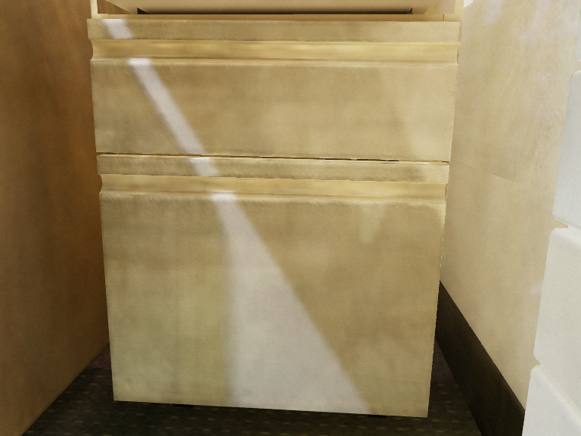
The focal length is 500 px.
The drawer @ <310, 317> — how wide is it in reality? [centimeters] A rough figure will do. 38 centimeters
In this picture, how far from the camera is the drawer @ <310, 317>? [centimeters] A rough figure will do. 58 centimeters or so.
